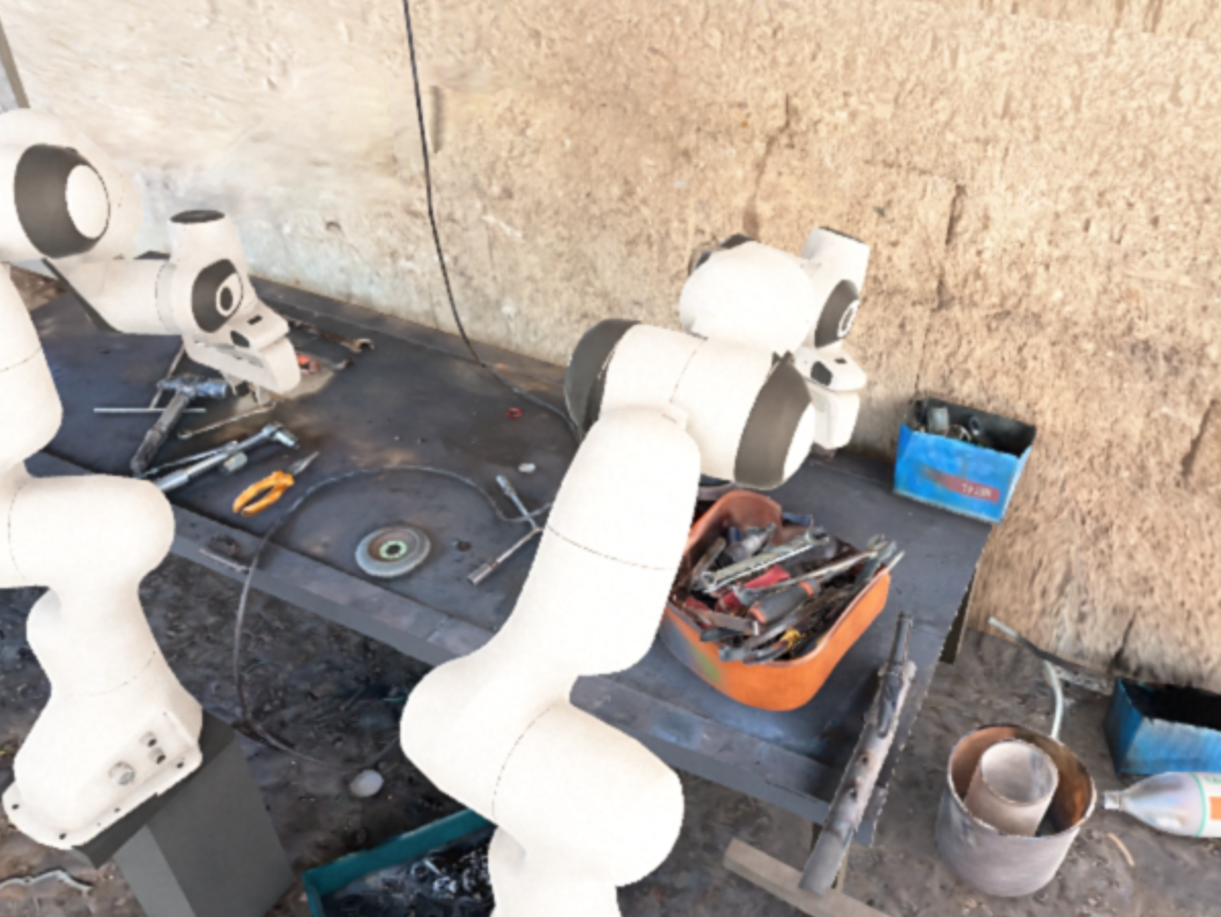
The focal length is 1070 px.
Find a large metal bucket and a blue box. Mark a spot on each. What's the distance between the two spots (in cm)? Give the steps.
Large metal bucket: at (979, 858), depth ≈ 149.7 cm
Blue box: at (954, 483), depth ≈ 163.4 cm
Offset in the image plane ≈ 52.5 cm
Depth offset = 163.4 − 149.7 = 13.7 cm
Total distance = √(offset in the image plane² + depth offset²) = √(52.5² + 13.7²) = 54.3 cm
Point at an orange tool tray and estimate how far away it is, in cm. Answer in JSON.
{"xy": [766, 677], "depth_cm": 131.2}
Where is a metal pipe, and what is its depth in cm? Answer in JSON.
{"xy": [883, 719], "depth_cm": 116.5}
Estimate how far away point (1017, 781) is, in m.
1.602
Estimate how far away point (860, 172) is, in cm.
156.1
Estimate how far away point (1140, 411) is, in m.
1.561
